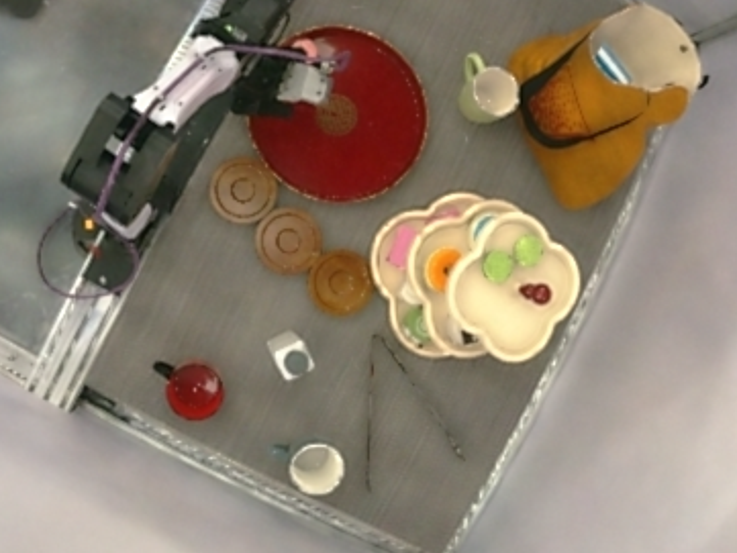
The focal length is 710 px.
Looking at this photo, what's the depth of the light green mug located at [480, 90] in centimetres? Answer in JSON.
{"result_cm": 121.8}

Looking at this photo, what's the depth of the mustard yellow tote bag located at [597, 131] in centimetres? Answer in JSON.
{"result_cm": 107.3}

Looking at this photo, what's the depth of the grey blue mug located at [325, 464] in centimetres? Answer in JSON.
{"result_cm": 115.9}

